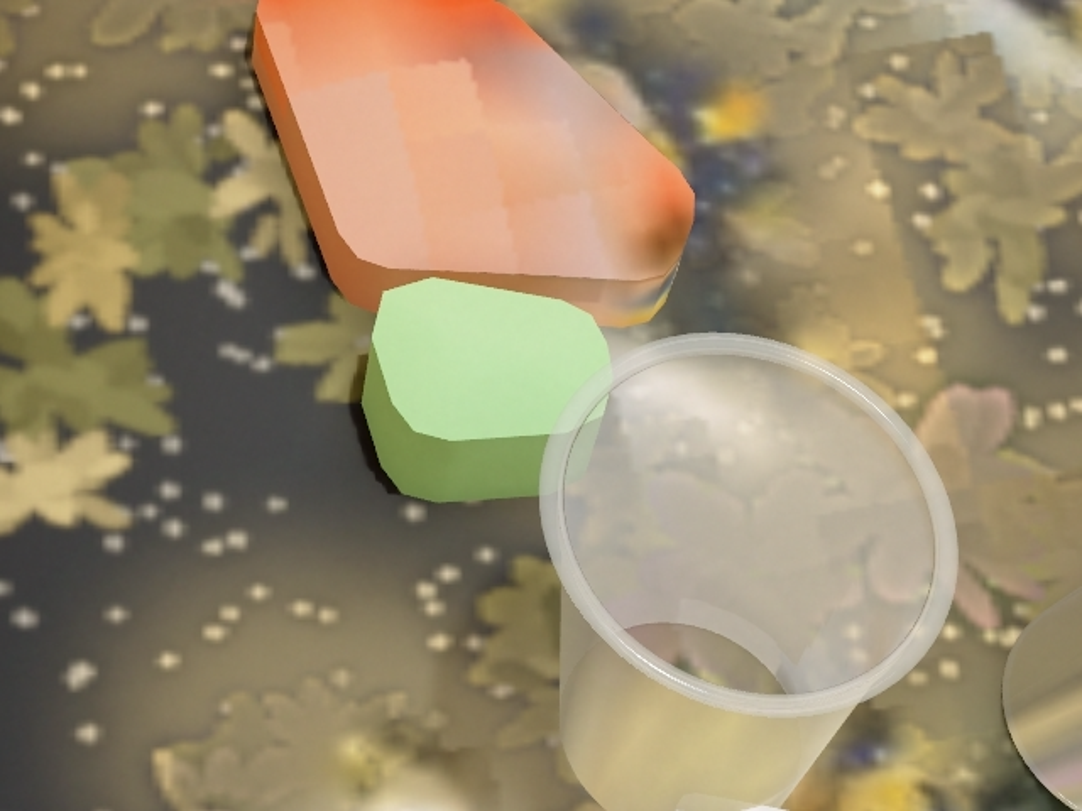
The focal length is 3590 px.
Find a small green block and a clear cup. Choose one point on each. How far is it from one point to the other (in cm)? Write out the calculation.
Small green block: at (480, 418), depth ≈ 64.9 cm
Clear cup: at (714, 522), depth ≈ 63.7 cm
Gap across the image ≈ 4.6 cm
Depth gap = 64.9 - 63.7 = 1.2 cm
Distance = sqrt(gap across the image^2 + depth gap^2) = sqrt(4.6^2 + 1.2^2) = 4.8 cm
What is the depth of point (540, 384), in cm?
65.1
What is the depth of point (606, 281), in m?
0.68
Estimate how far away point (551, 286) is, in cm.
67.9
